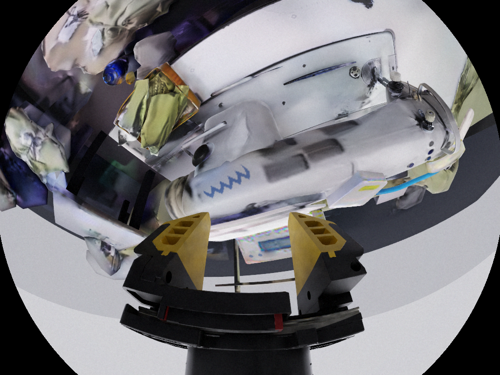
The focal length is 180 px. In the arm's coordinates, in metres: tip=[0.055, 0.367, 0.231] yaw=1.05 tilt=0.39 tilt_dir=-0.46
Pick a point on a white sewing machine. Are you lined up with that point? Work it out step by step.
White sewing machine: pixel (252, 128)
Spot straight below the gripper: (246, 82)
Gap right in the picture ≈ 0.009 m
Gap up in the picture ≈ -0.035 m
Picture right, in the arm's axes = (cos(yaw), sin(yaw)) = (cos(1.05), sin(1.05)) = (0.498, 0.867)
Picture up, in the arm's axes = (-sin(yaw), cos(yaw)) = (-0.867, 0.498)
Move = gap right · picture right + gap up · picture up = 0.009 · (0.498, 0.867) + (-0.035) · (-0.867, 0.498) = (0.035, -0.010) m
Goal = tip + move = (0.055, 0.367) + (0.035, -0.010) = (0.090, 0.357) m
Distance to move = √(0.035² + (-0.010)²) = 0.036 m
Lined up (within 0.02 m)? 0.036 ≥ 0.02, so no
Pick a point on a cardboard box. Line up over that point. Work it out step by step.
Cardboard box: pixel (168, 72)
Spot straight below the gripper: (246, 82)
Gap right in the picture ≈ -0.138 m
Gap up in the picture ≈ 0.046 m
Picture right, in the arm's axes = (cos(yaw), sin(yaw)) = (cos(1.05), sin(1.05)) = (0.498, 0.867)
Picture up, in the arm's axes = (-sin(yaw), cos(yaw)) = (-0.867, 0.498)
Move = gap right · picture right + gap up · picture up = -0.138 · (0.498, 0.867) + 0.046 · (-0.867, 0.498) = (-0.109, -0.097) m
Goal = tip + move = (0.055, 0.367) + (-0.109, -0.097) = (-0.054, 0.270) m
Distance to move = √((-0.109)² + (-0.097)²) = 0.146 m
Already lined up (within 0.02 m)? 0.146 ≥ 0.02, so no
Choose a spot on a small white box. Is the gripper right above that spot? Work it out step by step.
Small white box: pixel (353, 197)
Spot straight below the gripper: (246, 82)
Gap right in the picture ≈ 0.134 m
Gap up in the picture ≈ -0.041 m
Picture right, in the arm's axes = (cos(yaw), sin(yaw)) = (cos(1.05), sin(1.05)) = (0.498, 0.867)
Picture up, in the arm's axes = (-sin(yaw), cos(yaw)) = (-0.867, 0.498)
Move = gap right · picture right + gap up · picture up = 0.134 · (0.498, 0.867) + (-0.041) · (-0.867, 0.498) = (0.102, 0.096) m
Goal = tip + move = (0.055, 0.367) + (0.102, 0.096) = (0.157, 0.463) m
Distance to move = √(0.102² + 0.096²) = 0.140 m
Lined up (within 0.02 m)? 0.140 ≥ 0.02, so no
